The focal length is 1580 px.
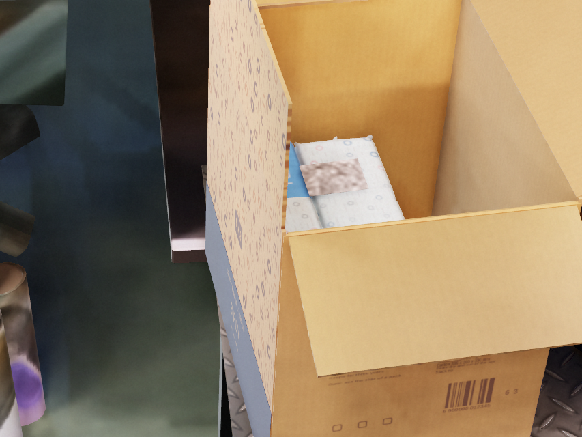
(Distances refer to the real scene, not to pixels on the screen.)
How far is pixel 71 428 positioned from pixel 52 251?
360mm

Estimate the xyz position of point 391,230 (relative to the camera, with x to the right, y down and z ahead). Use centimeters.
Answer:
(8.3, 1.0, 129.7)

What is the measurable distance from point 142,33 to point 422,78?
1305mm

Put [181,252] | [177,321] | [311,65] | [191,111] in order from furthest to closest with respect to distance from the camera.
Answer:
[177,321], [191,111], [181,252], [311,65]

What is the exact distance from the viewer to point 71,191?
2522 millimetres

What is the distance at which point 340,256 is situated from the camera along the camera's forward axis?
1279 millimetres

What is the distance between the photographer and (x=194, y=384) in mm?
2223

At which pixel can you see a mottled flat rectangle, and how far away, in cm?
(324, 184), 157.4 cm

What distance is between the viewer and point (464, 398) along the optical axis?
1466 millimetres

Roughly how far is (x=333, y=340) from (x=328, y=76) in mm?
437

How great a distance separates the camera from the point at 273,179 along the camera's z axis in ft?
4.233

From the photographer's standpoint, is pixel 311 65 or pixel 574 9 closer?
pixel 574 9

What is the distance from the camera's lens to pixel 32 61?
5.835 ft

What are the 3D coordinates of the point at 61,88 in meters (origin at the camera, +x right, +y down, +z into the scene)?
(-0.263, -0.149, 1.805)

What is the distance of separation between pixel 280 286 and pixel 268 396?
151 mm

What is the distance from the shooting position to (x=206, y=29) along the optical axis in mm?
2316

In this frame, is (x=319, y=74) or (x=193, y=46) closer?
(x=319, y=74)

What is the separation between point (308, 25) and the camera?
1.560 meters
